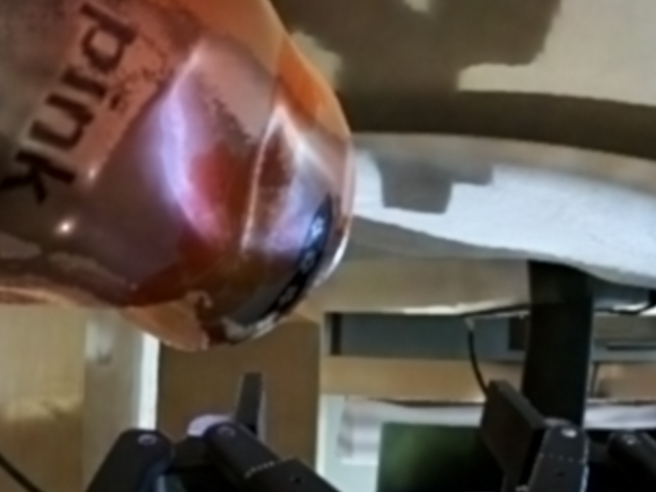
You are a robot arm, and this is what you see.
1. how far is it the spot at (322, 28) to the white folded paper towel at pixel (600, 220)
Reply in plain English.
Taking depth into account, the spot at (322, 28) and the white folded paper towel at pixel (600, 220) are 3.6 inches apart.
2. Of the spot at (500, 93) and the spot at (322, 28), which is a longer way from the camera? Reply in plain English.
Between the spot at (322, 28) and the spot at (500, 93), the one that lies farther from the camera is the spot at (500, 93).
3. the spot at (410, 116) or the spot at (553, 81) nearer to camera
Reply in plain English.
Between the spot at (553, 81) and the spot at (410, 116), the nearer to the camera turns out to be the spot at (553, 81).
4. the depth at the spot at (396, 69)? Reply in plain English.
The camera sees the spot at (396, 69) at a depth of 4.4 inches.
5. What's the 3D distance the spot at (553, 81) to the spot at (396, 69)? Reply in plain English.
The Euclidean distance from the spot at (553, 81) to the spot at (396, 69) measures 1.5 inches.
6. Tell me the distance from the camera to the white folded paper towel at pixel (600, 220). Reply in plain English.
From the lens, the white folded paper towel at pixel (600, 220) is about 5.0 inches away.
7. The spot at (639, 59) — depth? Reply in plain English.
The photo places the spot at (639, 59) at a depth of 3.7 inches.
